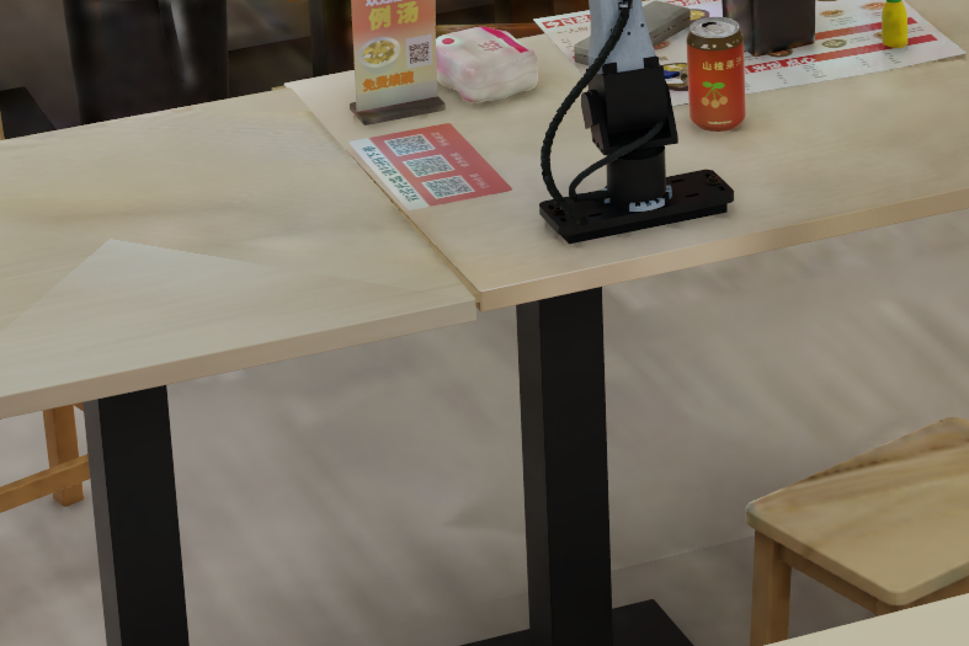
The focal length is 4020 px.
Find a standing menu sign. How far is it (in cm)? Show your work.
Location: (379, 70)
Edges: (353, 54), (435, 46)
Apparent size = √((435 - 353)² + (54 - 46)²) = 82 px
True size ≈ 9.7 cm
Depth = focal length · true size / apparent size = 4020 · 9.7 / 82 = 475.5 cm
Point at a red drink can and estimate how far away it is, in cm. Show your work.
Location: (713, 65)
Edges: (714, 17), (718, 131)
Apparent size = √((718 - 714)² + (131 - 17)²) = 114 px
True size ≈ 12.6 cm
Depth = focal length · true size / apparent size = 4020 · 12.6 / 114 = 444.3 cm
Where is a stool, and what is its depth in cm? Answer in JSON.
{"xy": [965, 479], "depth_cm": 434.7}
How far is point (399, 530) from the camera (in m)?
5.172
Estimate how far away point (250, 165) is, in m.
4.388
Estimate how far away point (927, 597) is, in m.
4.199
